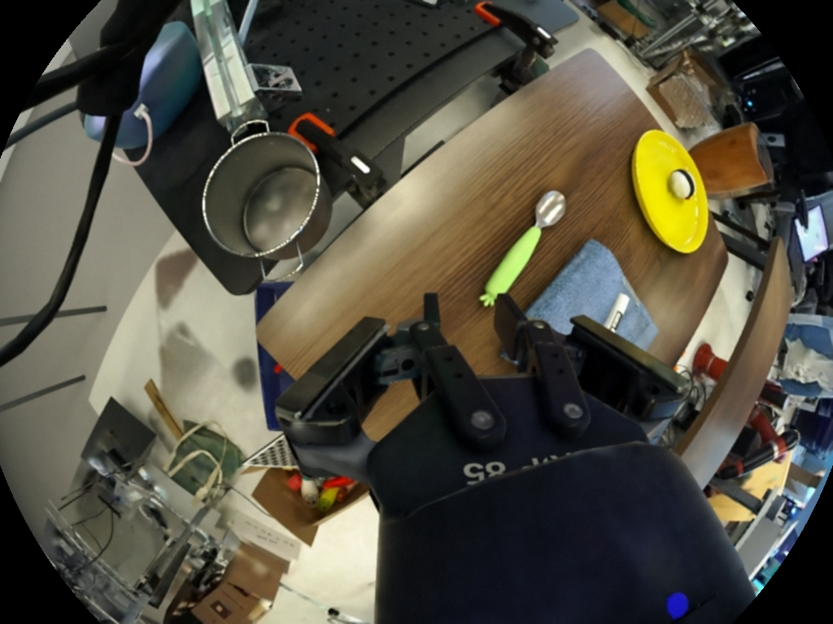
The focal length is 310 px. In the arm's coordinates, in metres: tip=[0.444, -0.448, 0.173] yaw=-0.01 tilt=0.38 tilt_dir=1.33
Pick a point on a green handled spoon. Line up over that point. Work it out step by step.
Green handled spoon: pixel (551, 213)
Spot straight below the gripper: (431, 298)
Offset right in the image ~ 0.134 m
Offset up in the image ~ 0.095 m
Image right, in the arm's axes = (cos(yaw), sin(yaw)) = (cos(-0.01), sin(-0.01)) = (1.000, -0.010)
Image up, in the arm's axes = (-sin(yaw), cos(yaw)) = (0.010, 1.000)
Move = offset right * image right + offset up * image up = 0.134 * (1.000, -0.010) + 0.095 * (0.010, 1.000) = (0.135, 0.094) m
New position = tip + move = (0.444, -0.448) + (0.135, 0.094) = (0.579, -0.354) m
Distance to move = sqrt(0.135**2 + 0.094**2) = 0.165 m
Lined up before the move (within 0.02 m)? 0.165 >= 0.02, so no
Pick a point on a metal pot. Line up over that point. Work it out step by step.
Metal pot: pixel (263, 206)
Spot straight below the gripper: (431, 298)
Offset right in the image ~ -0.159 m
Offset up in the image ~ 0.087 m
Image right, in the arm's axes = (cos(yaw), sin(yaw)) = (cos(-0.01), sin(-0.01)) = (1.000, -0.010)
Image up, in the arm's axes = (-sin(yaw), cos(yaw)) = (0.010, 1.000)
Move = offset right * image right + offset up * image up = -0.159 * (1.000, -0.010) + 0.087 * (0.010, 1.000) = (-0.158, 0.089) m
New position = tip + move = (0.444, -0.448) + (-0.158, 0.089) = (0.286, -0.359) m
Distance to move = sqrt((-0.158)**2 + 0.089**2) = 0.181 m
Lined up before the move (within 0.02 m)? 0.181 >= 0.02, so no
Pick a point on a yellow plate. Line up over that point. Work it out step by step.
Yellow plate: pixel (648, 170)
Spot straight below the gripper: (431, 298)
Offset right in the image ~ 0.311 m
Offset up in the image ~ 0.185 m
Image right, in the arm's axes = (cos(yaw), sin(yaw)) = (cos(-0.01), sin(-0.01)) = (1.000, -0.010)
Image up, in the arm's axes = (-sin(yaw), cos(yaw)) = (0.010, 1.000)
Move = offset right * image right + offset up * image up = 0.311 * (1.000, -0.010) + 0.185 * (0.010, 1.000) = (0.313, 0.182) m
New position = tip + move = (0.444, -0.448) + (0.313, 0.182) = (0.757, -0.266) m
Distance to move = sqrt(0.313**2 + 0.182**2) = 0.362 m
Lined up before the move (within 0.02 m)? 0.362 >= 0.02, so no
